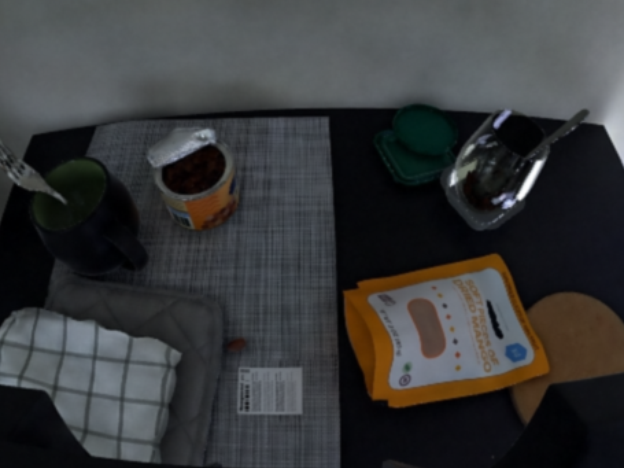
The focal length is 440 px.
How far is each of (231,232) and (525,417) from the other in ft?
1.194

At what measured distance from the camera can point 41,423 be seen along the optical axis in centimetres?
4.6

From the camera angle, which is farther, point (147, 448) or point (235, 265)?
point (235, 265)

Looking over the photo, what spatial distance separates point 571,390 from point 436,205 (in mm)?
464

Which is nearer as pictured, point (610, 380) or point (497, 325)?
point (610, 380)

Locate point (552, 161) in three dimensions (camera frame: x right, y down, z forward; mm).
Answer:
(332, -105, 537)

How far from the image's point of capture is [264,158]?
20.58 inches

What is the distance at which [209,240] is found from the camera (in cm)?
46.6

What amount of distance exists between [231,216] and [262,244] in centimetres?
5.1

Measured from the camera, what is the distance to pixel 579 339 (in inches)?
15.82

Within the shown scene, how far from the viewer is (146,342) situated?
1.225 feet

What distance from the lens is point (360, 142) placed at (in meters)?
0.541

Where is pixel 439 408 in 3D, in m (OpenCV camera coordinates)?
(0.122, 0.165, 0.380)

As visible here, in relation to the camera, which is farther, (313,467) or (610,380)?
(313,467)

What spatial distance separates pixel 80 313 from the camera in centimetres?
41.3

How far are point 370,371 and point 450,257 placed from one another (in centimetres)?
16.0

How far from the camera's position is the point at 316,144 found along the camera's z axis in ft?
1.748
